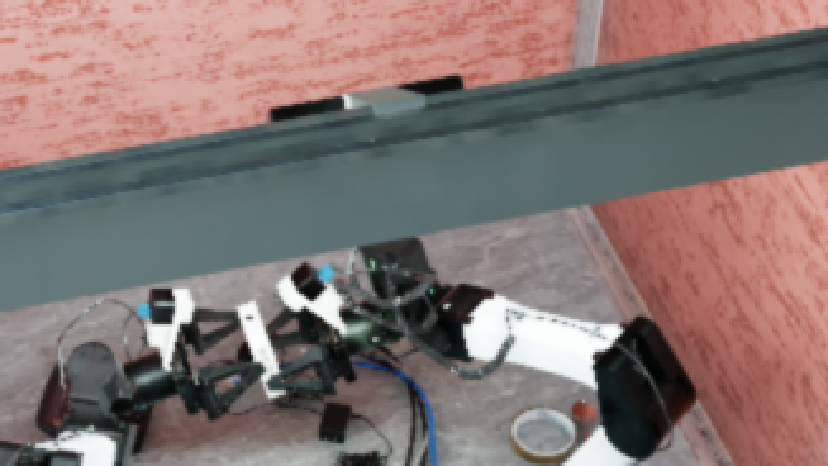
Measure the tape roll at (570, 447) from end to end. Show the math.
Real size: about 9.3 cm
Edges: (509, 436), (576, 436)
Size in pixels = 576 - 509 = 67 px
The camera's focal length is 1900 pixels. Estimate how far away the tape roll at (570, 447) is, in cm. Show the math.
Depth = focal length * real size / size in pixels = 1900 * 9.3 / 67 = 263.7 cm
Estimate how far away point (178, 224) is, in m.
1.479
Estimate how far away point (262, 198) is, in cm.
148.0
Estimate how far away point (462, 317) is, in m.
2.127
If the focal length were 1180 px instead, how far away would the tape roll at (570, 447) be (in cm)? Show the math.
Depth = focal length * real size / size in pixels = 1180 * 9.3 / 67 = 163.8 cm
